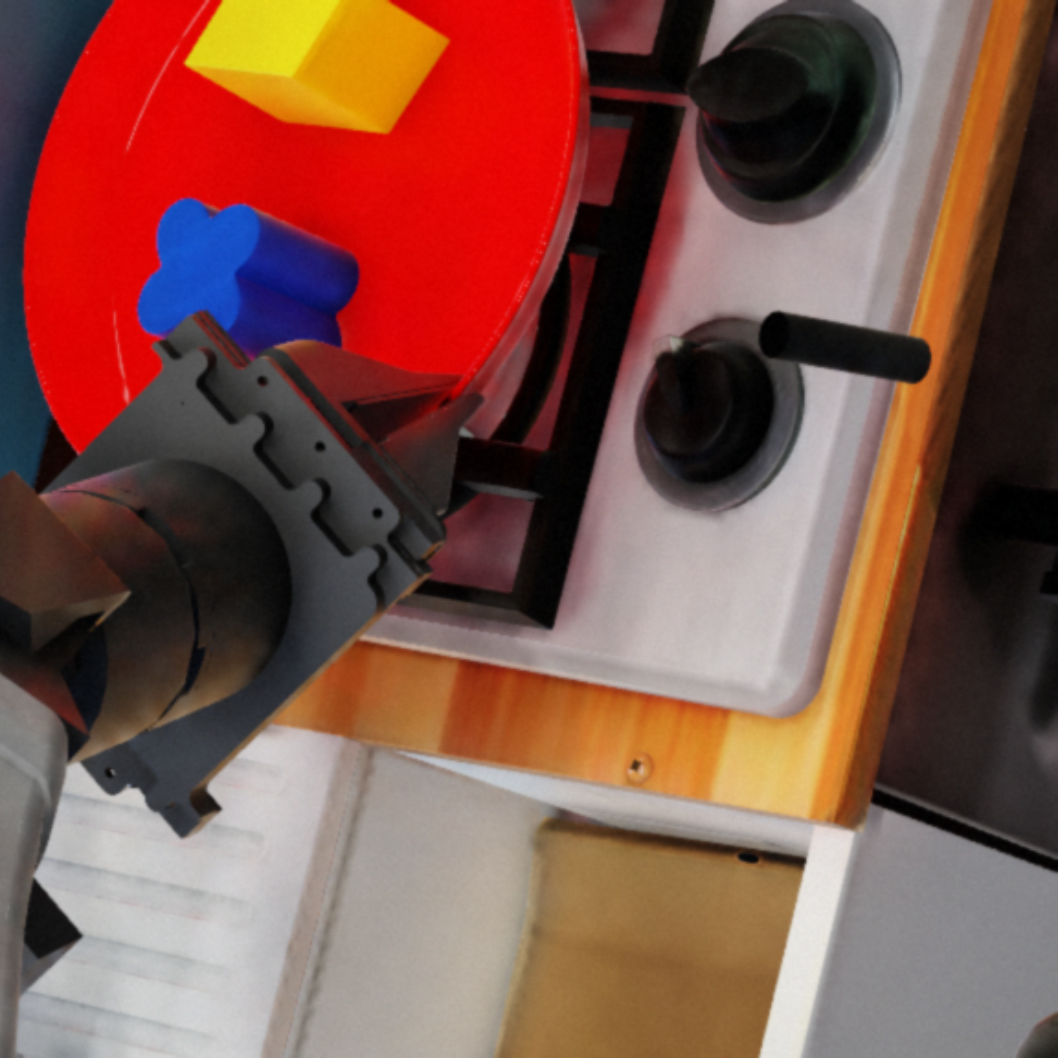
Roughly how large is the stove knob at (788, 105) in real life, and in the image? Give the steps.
True span ≈ 4.8 cm
Endpoints: (707, 154), (872, 55)
Span in the image = √((872 - 707)² + (154 - 55)²) = 192 px
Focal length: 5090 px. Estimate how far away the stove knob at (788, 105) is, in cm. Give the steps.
Distance from the camera = focal length · true span / span in the image = 5090 · 4.8 / 192 = 127.2 cm
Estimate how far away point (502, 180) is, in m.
1.258
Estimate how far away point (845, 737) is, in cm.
123.4
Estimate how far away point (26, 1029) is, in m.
1.386
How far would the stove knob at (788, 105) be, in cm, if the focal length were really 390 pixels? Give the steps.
Distance from the camera = focal length · true span / span in the image = 390 · 4.8 / 192 = 9.8 cm
